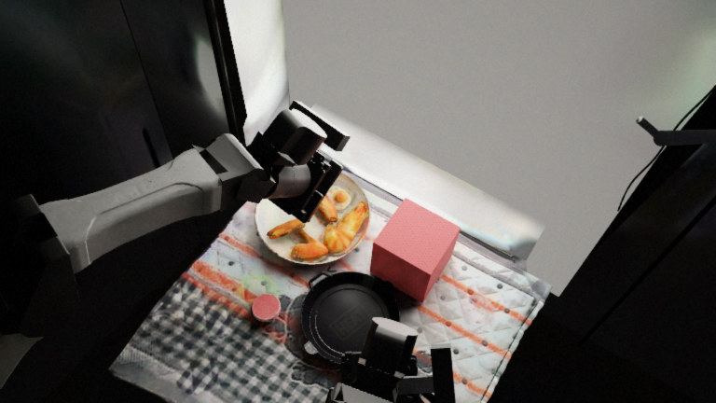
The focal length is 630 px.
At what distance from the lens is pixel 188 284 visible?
1011mm

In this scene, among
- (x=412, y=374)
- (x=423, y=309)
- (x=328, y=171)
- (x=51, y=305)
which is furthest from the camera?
(x=423, y=309)

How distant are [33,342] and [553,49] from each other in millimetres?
735

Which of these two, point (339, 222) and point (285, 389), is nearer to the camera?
point (285, 389)

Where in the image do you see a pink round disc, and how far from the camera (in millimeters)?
[266, 305], 968 millimeters

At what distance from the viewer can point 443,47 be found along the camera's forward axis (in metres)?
0.96

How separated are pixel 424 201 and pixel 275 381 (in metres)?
0.41

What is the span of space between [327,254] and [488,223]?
29.7 centimetres

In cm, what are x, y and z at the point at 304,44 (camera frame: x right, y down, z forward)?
(-9.7, -28.4, 114.4)

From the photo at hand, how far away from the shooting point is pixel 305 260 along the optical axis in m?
1.02

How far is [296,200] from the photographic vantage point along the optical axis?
91.0 centimetres

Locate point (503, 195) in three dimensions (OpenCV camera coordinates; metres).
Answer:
(0.262, -0.011, 1.133)

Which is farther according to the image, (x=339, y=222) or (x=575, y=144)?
(x=339, y=222)

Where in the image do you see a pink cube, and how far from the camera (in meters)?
[418, 242], 0.955 meters

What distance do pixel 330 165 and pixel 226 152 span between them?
0.20 meters

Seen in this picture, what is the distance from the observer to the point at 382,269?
39.32 inches

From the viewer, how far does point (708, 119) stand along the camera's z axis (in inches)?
31.45

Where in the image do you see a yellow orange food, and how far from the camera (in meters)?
[336, 245], 1.029 meters

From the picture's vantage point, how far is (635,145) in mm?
888

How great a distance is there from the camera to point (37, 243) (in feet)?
2.17
